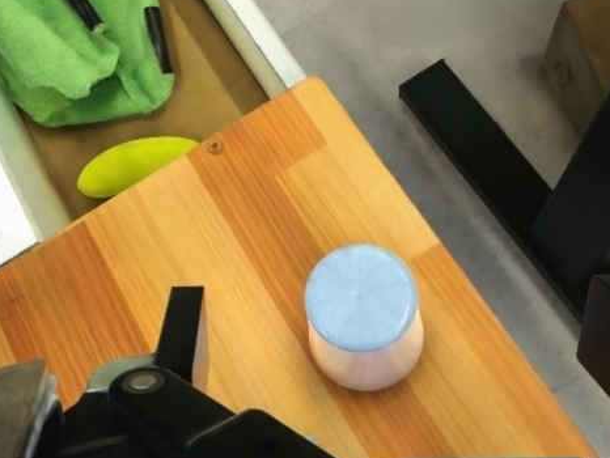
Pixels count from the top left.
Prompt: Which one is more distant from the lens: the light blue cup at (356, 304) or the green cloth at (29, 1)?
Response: the green cloth

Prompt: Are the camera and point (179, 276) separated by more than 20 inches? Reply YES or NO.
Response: NO

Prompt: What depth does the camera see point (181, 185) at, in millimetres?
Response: 337 millimetres

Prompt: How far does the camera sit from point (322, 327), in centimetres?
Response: 23.6 centimetres

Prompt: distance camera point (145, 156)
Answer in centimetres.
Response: 41.5 centimetres

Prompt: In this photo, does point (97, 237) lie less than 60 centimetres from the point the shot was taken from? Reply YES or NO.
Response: YES

